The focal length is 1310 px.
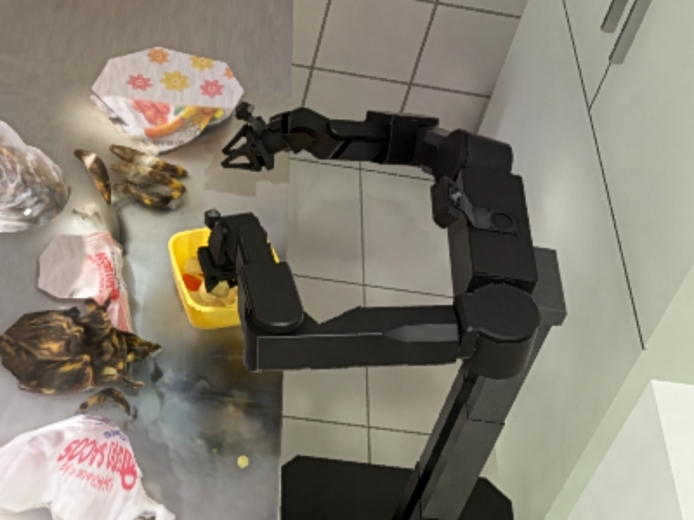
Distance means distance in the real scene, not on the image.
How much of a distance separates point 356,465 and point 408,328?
125.1 centimetres

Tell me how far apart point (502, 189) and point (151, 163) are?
84.5 cm

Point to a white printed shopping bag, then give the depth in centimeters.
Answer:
(92,448), 218.7 centimeters

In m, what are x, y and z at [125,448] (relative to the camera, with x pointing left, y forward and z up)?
(0.371, 2.216, -0.316)

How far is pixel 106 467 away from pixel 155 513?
11.6 centimetres

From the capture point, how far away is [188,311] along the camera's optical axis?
8.189ft

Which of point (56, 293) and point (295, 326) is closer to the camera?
point (295, 326)

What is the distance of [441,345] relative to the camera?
6.871 ft

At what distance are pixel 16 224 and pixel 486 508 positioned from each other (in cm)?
138.8

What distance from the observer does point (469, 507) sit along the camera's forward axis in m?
3.259

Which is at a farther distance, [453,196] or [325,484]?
[325,484]

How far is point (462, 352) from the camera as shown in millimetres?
2117

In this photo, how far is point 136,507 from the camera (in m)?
2.205

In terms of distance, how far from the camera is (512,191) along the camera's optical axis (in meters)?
2.315

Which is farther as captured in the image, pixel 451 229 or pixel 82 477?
pixel 451 229

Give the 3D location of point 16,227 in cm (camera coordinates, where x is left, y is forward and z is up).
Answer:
(65.0, 257.7, 6.3)

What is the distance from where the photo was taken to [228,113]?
297.8cm

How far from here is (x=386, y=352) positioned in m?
2.086
